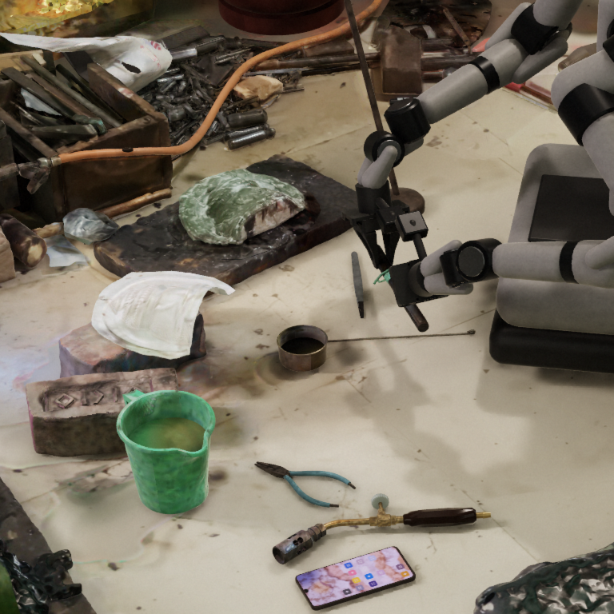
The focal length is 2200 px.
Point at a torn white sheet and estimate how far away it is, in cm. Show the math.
Location: (120, 56)
Edge pixels: (4, 37), (166, 71)
Apparent size = sqrt((166 - 4)**2 + (71 - 37)**2) = 166 px
True size ~ 33.2 cm
Distance = focal length * true size / apparent size = 2200 * 33.2 / 166 = 440.0 cm
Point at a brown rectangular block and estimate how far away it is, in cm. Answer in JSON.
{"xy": [400, 49], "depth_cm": 437.6}
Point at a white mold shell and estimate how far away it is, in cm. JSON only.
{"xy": [165, 314], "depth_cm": 357.8}
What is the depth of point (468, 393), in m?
3.554
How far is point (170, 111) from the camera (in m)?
4.243
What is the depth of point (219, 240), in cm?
386.0
